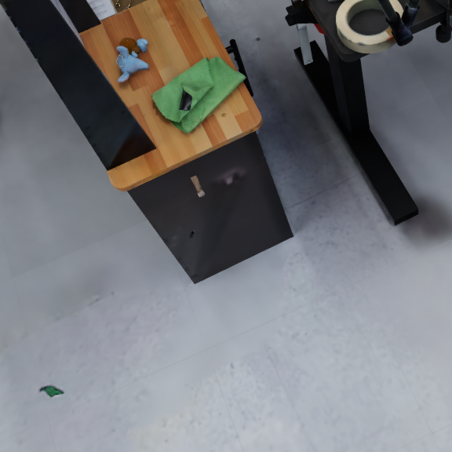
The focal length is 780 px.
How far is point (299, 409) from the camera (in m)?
1.787
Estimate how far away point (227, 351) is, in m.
1.865
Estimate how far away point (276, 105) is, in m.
2.160
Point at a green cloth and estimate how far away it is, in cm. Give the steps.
Pixel: (198, 93)
Edge pixels: (167, 118), (224, 61)
Apparent size = √((224 - 167)² + (118 - 61)²) = 81 px
True size ≈ 16.0 cm
Depth = focal length · true size / apparent size = 780 · 16.0 / 81 = 154.1 cm
